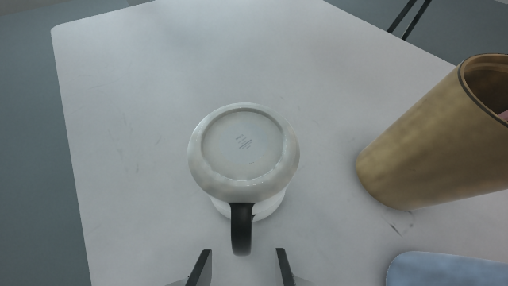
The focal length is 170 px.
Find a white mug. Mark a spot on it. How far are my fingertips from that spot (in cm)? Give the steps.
Where the fingertips would meet: pixel (243, 260), depth ≈ 12.1 cm
White mug: pixel (255, 175), depth ≈ 11.8 cm
Ahead = object depth − fingertip depth = 11.8 − 12.1 = -0.3 cm
Right of the fingertips ≈ 0.8 cm
Down from the fingertips ≈ -6.0 cm
Straight-line distance = √(ahead² + right² + down²) = √((-0.3)² + 0.8² + (-6.0)²) = 6.1 cm
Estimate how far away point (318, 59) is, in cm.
32.9
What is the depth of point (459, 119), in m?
0.11
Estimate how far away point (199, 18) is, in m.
0.41
